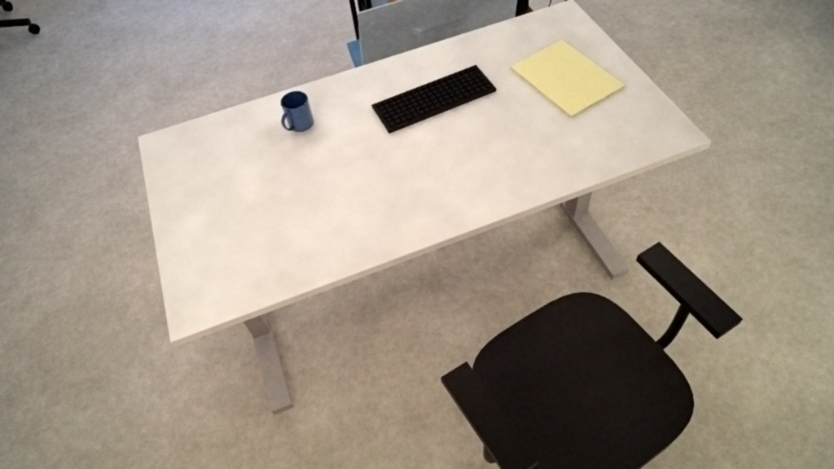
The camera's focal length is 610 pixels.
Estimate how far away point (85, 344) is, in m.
2.27
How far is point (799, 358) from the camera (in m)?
2.02
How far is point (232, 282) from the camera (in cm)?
151.7
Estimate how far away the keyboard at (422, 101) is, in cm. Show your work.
Real size ≈ 35.7 cm
Edges: (379, 119), (486, 77)
Apparent size = √((486 − 379)² + (119 − 77)²) = 115 px
Distance = focal length × real size / apparent size = 610 × 35.7 / 115 = 189.4 cm
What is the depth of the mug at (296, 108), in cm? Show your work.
Real size ≈ 12.0 cm
Edges: (296, 91), (298, 132)
Apparent size = √((298 − 296)² + (132 − 91)²) = 41 px
Distance = focal length × real size / apparent size = 610 × 12.0 / 41 = 178.5 cm
